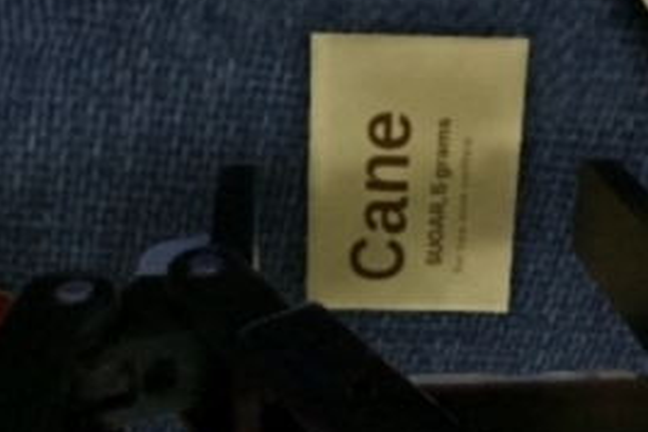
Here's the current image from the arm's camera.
Could you tell me the width of the sugar packet? Tell me briefly.
=> 4.7 cm or so.
